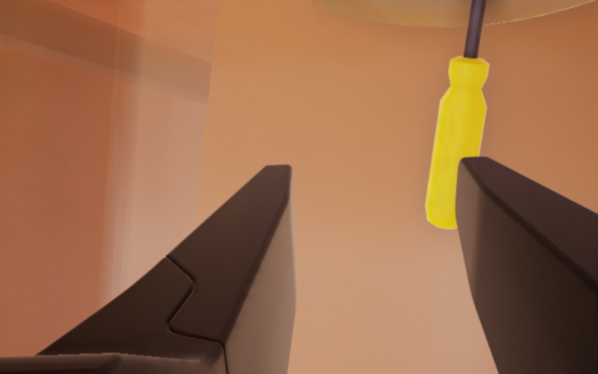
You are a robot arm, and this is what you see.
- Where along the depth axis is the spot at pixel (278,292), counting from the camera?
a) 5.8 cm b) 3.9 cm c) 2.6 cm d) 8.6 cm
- d
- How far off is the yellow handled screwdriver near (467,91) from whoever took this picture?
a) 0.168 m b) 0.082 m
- a
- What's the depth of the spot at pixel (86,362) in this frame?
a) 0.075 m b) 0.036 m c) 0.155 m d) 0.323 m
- b
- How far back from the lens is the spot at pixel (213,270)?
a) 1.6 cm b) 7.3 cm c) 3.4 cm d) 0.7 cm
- b
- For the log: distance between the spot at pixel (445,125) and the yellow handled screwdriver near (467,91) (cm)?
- 0.9 cm
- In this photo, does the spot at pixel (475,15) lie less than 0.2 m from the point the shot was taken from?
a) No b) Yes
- b
